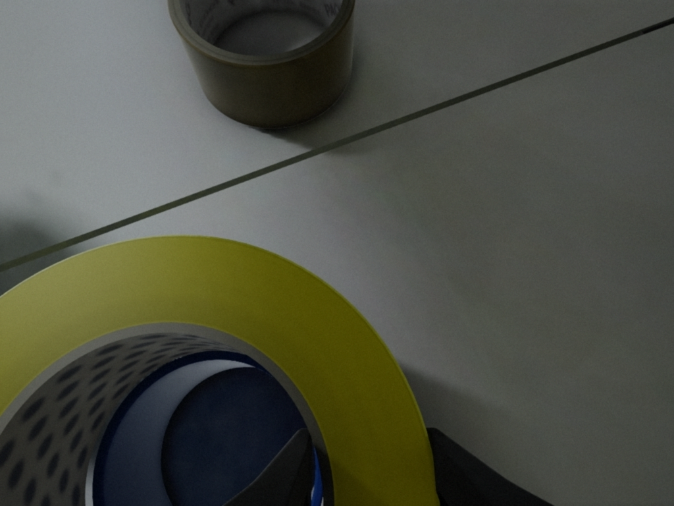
* **the tape roll at x=282, y=96 lateral position vs fingertips (mm; count left as positive):** 34
* **the tape roll at x=282, y=96 approach depth from the jaw tips (mm):** 125
* **the tape roll at x=282, y=96 vert. offset from the gripper axis, wrist cam (mm; positive means up):** 97
